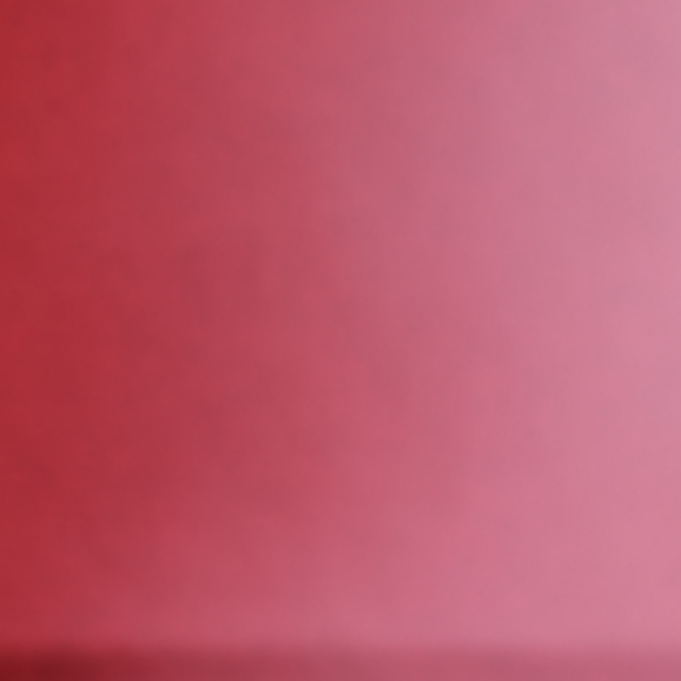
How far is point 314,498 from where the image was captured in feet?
0.725

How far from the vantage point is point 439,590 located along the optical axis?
0.222 meters

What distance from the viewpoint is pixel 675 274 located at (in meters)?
0.211

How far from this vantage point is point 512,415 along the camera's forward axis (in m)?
0.216

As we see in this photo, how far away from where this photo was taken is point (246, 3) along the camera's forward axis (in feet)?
0.684

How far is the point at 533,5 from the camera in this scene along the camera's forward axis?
0.206 meters

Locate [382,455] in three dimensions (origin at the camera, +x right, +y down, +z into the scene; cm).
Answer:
(0.5, 1.5, 21.9)

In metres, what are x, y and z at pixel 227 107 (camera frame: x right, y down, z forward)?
(-0.014, -0.029, 0.211)

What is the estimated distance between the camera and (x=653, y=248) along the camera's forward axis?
21.0 cm

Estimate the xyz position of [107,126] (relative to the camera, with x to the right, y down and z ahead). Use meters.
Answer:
(-0.029, -0.026, 0.213)

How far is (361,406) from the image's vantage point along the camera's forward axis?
0.218m

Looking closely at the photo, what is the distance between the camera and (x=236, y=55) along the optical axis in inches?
8.27
